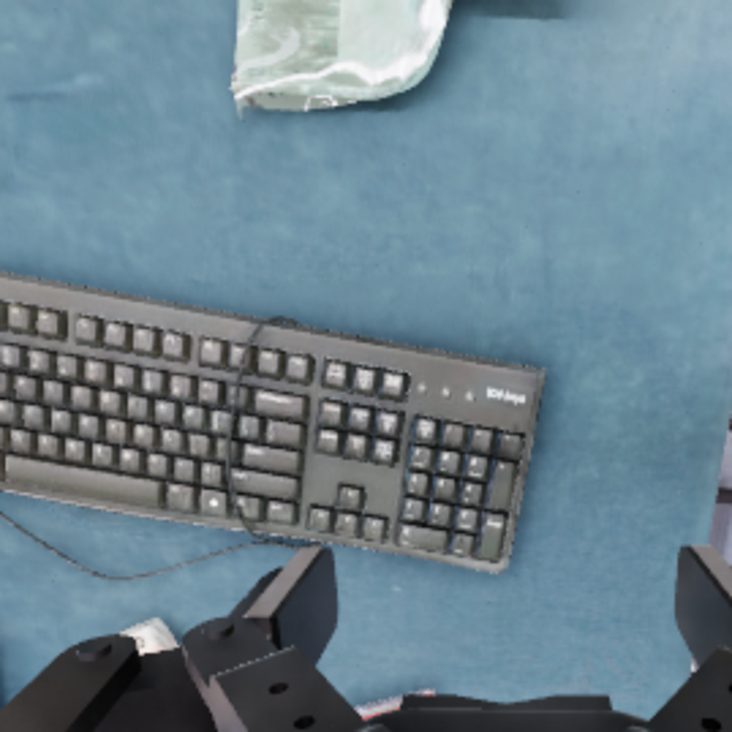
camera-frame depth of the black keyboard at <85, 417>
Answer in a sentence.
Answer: The estimated depth of the black keyboard at <85, 417> from the camera is 45.2 centimetres.
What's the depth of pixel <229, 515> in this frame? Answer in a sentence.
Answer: The scene depth at pixel <229, 515> is 43.8 centimetres.
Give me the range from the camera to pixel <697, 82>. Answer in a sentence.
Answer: Along the camera's viewing axis, pixel <697, 82> is 36.6 centimetres out.
